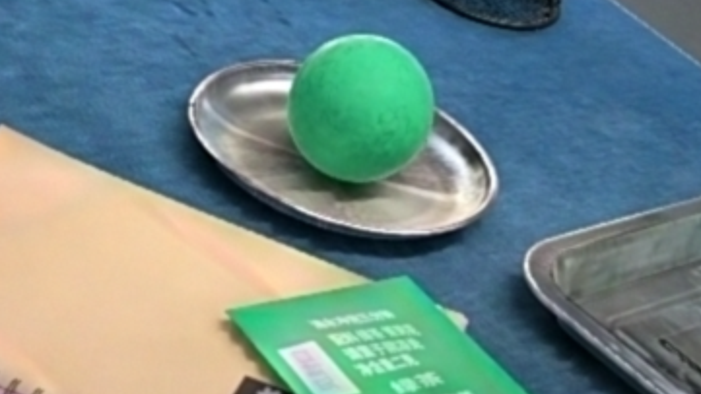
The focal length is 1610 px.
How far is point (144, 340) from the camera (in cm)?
55.9
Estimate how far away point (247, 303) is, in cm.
59.1
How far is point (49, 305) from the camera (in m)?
0.563
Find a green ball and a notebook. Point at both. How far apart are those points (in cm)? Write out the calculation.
Green ball: at (371, 103), depth ≈ 66.1 cm
Notebook: at (37, 305), depth ≈ 56.1 cm
Difference across the image ≈ 15.2 cm
Depth difference = 66.1 - 56.1 = 10.0 cm
Distance = √(difference across the image² + depth difference²) = √(15.2² + 10.0²) = 18.2 cm
